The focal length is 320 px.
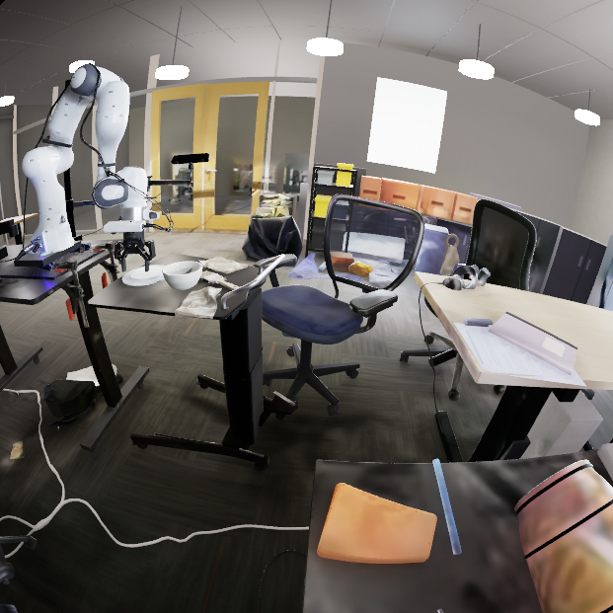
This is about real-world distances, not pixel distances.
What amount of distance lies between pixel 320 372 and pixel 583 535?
1.37 m

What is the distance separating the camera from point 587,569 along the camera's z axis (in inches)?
7.93

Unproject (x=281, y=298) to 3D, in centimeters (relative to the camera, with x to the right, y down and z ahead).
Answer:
(-11.0, -3.6, 143.7)

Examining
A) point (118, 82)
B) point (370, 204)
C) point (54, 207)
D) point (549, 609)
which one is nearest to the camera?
point (549, 609)

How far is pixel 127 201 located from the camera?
2.855 ft

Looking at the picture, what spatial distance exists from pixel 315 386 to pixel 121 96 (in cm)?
142.0

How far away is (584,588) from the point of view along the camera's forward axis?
0.18 meters

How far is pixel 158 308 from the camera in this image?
857mm

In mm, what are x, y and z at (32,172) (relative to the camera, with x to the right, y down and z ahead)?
(-905, -463, 726)

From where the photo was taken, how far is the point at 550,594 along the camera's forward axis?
8.92 inches

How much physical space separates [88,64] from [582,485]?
5.010 ft

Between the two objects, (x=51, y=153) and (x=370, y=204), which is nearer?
(x=51, y=153)

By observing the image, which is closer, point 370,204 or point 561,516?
point 561,516

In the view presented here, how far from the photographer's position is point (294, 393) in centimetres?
146.7

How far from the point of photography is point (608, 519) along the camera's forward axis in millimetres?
234

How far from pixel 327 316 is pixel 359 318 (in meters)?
0.14

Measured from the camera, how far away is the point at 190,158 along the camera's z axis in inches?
48.12
